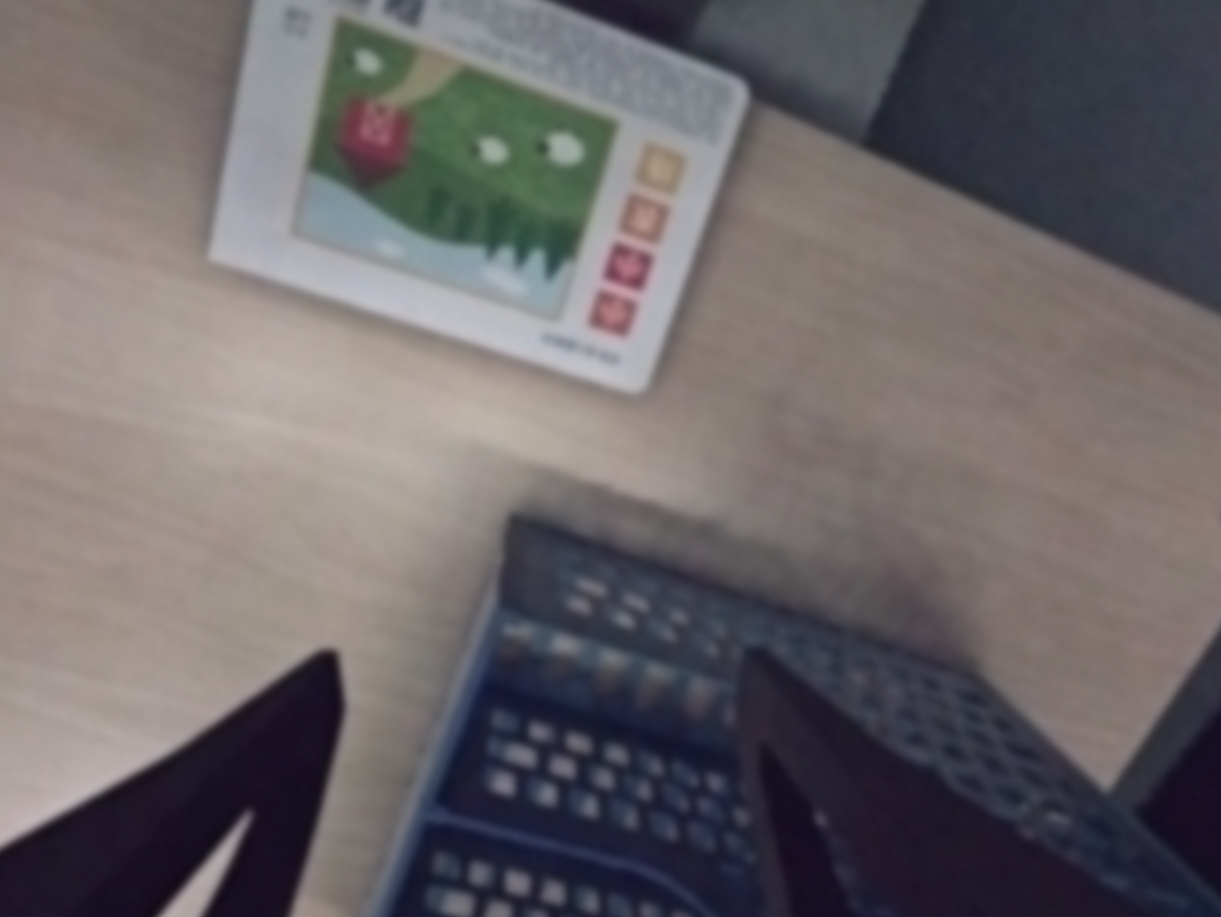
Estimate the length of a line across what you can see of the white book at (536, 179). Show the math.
True size ≈ 17.9 cm
Endpoints: (237, 74), (701, 237)
Size in the image = √((701 − 237)² + (237 − 74)²) = 492 px
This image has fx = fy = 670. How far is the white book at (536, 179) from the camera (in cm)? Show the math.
Depth = focal length × true size / size in the image = 670 × 17.9 / 492 = 24.4 cm
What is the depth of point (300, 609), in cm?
31.0
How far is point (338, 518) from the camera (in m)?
0.300
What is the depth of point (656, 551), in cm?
31.3
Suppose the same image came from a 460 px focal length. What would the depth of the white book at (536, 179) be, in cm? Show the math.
Depth = focal length × true size / size in the image = 460 × 17.9 / 492 = 16.7 cm
